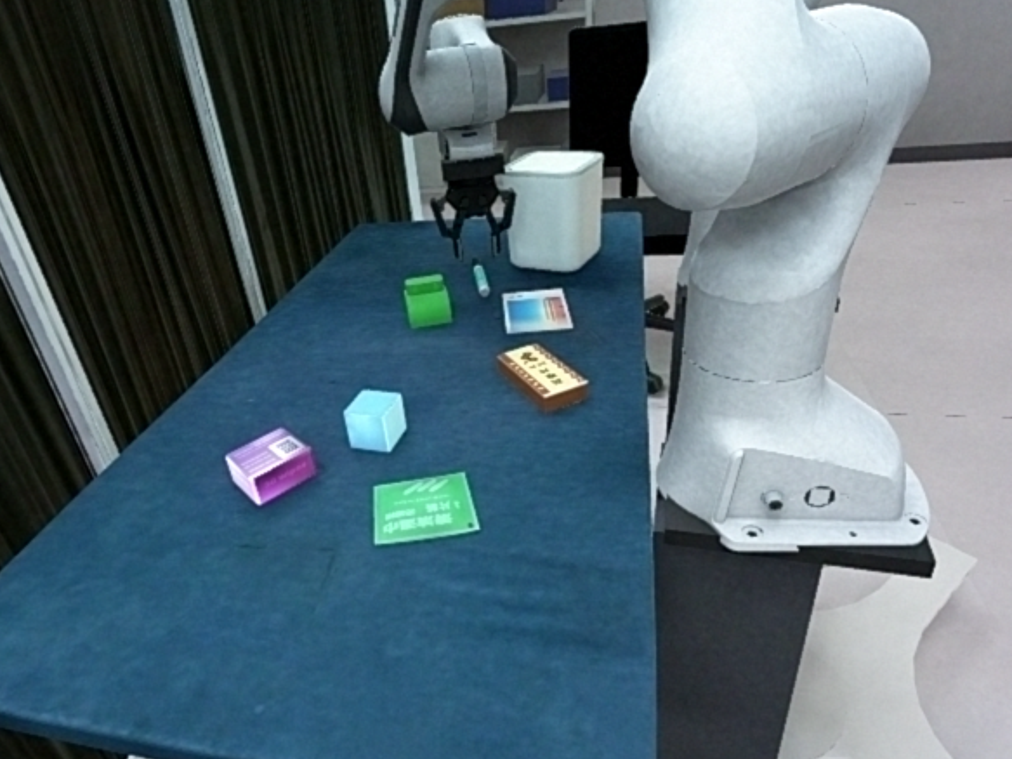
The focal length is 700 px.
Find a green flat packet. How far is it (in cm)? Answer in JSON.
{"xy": [408, 514], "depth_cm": 67.1}
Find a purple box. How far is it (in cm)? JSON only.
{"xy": [294, 459], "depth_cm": 72.4}
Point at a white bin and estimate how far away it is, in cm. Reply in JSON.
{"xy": [565, 211], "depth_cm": 110.5}
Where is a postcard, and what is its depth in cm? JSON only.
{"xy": [544, 310], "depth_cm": 104.6}
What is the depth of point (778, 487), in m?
0.573
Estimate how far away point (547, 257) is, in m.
1.164
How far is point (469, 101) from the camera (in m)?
0.895
